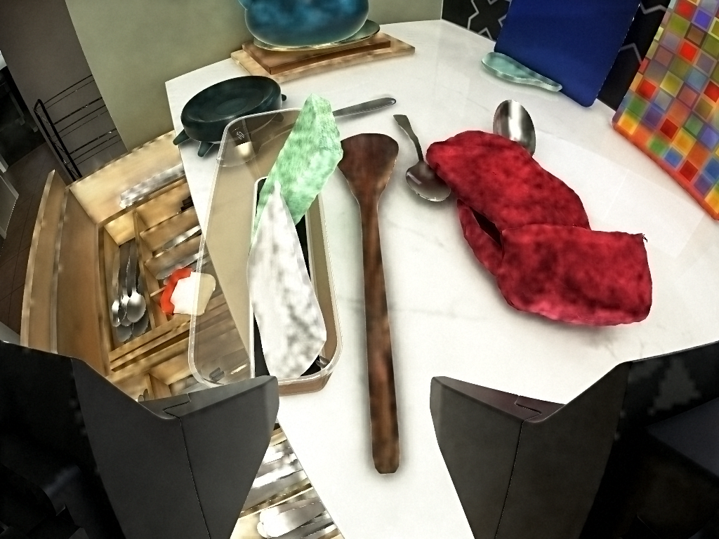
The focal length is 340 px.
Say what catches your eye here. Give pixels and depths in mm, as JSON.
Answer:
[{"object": "brown cooking spoon", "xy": [380, 151], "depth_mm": 318}, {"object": "metal spoon", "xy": [430, 184], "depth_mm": 303}, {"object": "white sponge", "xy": [272, 281], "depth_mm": 172}, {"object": "red cloth", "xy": [515, 222], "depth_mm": 233}]

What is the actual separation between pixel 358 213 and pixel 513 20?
20.64 inches

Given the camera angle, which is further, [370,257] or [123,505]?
[370,257]

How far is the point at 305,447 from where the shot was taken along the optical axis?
0.596ft

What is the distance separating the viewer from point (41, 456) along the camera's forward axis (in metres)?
0.026

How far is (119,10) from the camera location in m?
0.352

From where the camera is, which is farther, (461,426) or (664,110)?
(664,110)

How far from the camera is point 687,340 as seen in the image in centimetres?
20.4

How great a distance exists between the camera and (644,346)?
0.677ft

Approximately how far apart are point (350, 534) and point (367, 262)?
177 millimetres

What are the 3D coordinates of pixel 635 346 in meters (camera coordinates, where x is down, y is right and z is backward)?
(0.061, 0.220, -0.207)

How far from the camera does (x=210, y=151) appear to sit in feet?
1.144

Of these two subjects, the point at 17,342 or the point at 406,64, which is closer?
the point at 406,64

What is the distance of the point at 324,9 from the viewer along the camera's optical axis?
38.4cm

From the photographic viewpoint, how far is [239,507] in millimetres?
62

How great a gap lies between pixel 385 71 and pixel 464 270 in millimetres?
371

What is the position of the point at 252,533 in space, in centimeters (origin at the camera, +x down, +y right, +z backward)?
(29.7, -12.0, -29.3)

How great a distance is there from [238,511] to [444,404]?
0.187 ft
